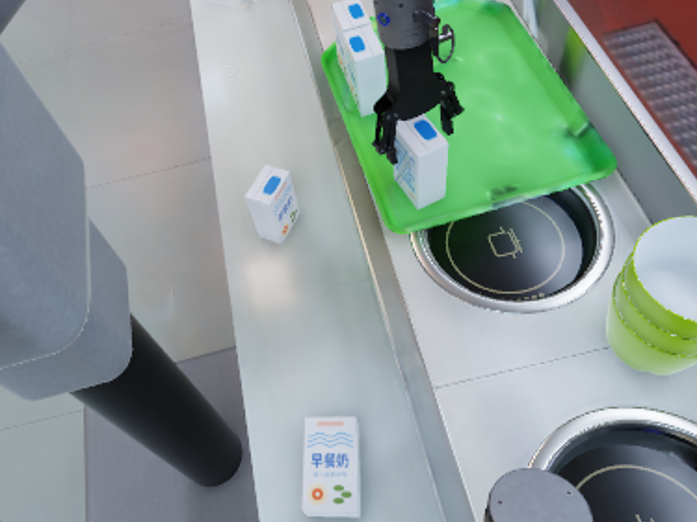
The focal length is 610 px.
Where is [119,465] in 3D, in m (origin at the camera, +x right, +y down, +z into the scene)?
(-0.495, 0.439, 1.298)

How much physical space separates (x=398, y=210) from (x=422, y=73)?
0.622 feet

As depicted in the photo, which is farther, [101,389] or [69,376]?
[101,389]

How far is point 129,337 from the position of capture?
2.325 feet

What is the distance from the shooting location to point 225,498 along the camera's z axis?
49.13 inches

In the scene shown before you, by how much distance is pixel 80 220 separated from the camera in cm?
59.1

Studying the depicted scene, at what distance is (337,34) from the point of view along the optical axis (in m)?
0.876

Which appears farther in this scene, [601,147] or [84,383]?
[601,147]

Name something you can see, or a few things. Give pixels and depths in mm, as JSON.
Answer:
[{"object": "milk carton", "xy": [276, 184], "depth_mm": 845}]

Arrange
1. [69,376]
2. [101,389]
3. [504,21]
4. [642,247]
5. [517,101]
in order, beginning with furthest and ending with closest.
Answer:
[504,21] > [517,101] > [101,389] > [69,376] > [642,247]

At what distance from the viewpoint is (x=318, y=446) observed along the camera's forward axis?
2.368 ft

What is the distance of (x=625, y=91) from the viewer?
747 mm

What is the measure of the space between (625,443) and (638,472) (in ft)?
0.096

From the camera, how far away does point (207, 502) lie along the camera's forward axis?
1.247m

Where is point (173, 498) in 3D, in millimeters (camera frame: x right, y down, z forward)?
(-363, 489, 1255)

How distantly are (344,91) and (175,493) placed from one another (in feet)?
2.910

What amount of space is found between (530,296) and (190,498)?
85.8 centimetres

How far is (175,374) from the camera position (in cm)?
92.5
